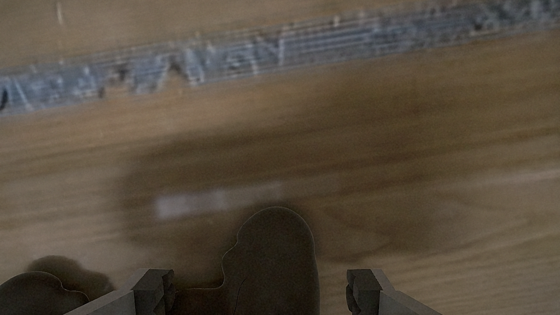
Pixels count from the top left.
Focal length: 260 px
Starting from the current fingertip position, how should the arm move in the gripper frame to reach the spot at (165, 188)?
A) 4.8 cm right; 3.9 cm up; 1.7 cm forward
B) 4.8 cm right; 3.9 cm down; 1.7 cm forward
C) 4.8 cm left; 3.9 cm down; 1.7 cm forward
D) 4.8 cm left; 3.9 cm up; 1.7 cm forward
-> D
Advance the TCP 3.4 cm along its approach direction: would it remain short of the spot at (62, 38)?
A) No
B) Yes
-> A
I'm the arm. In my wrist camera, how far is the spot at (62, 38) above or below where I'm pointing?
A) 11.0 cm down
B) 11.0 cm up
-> B
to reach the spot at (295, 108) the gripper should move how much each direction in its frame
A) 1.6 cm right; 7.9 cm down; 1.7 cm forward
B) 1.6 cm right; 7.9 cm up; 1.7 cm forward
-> B
